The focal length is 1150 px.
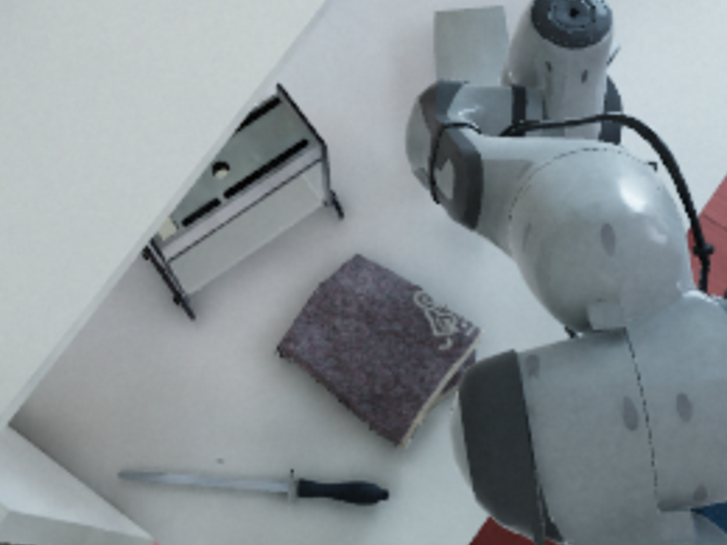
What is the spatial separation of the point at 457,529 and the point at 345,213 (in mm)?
383

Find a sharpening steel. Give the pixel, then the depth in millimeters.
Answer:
(300, 487), 1258 millimeters

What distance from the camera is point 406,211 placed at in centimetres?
136.3

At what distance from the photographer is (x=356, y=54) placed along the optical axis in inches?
55.66

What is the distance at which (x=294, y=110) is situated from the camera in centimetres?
117.1

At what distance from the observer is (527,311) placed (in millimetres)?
1333

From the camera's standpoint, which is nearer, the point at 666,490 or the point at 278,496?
the point at 666,490

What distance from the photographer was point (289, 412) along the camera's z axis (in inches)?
51.21

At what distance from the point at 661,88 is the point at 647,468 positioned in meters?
0.851

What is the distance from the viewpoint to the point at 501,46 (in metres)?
1.358

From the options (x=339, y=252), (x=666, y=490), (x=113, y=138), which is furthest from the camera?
(x=339, y=252)

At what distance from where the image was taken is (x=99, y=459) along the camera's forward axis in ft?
4.214

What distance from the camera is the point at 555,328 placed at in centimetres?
132.9

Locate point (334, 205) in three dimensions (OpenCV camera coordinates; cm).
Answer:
(-3.4, -7.8, 133.4)

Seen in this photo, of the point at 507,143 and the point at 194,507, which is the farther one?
the point at 194,507

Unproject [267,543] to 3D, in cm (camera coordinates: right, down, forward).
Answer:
(-10.6, 29.9, 126.3)

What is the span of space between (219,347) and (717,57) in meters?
0.690

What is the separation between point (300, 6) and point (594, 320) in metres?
0.333

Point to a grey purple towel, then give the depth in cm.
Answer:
[348, 336], 128.1 cm
